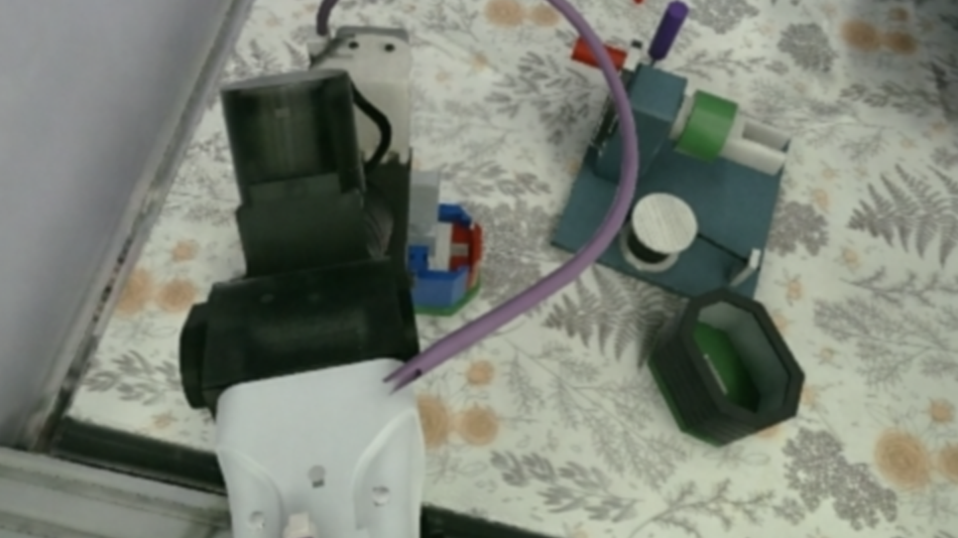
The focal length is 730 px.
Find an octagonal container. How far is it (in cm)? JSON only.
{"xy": [694, 353], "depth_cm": 49.7}
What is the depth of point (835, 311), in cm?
60.0
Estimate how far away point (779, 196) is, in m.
0.65
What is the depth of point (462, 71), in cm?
69.6
